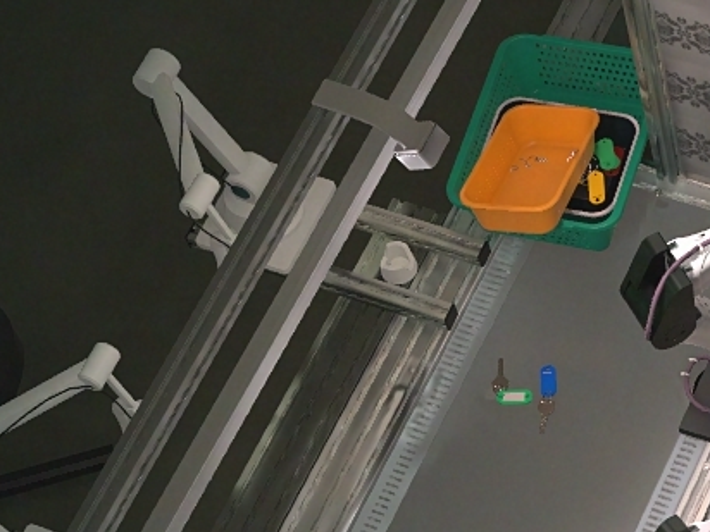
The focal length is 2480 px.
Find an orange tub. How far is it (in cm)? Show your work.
Pixel: (493, 195)
Endpoints: (487, 142), (575, 187)
Size in the image = √((575 - 487)² + (187 - 142)²) = 99 px
Actual size ≈ 14.6 cm
Depth = focal length · actual size / size in the image = 2480 · 14.6 / 99 = 365.7 cm
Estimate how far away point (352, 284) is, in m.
3.575
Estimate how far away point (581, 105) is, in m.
3.713
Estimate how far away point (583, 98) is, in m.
3.718
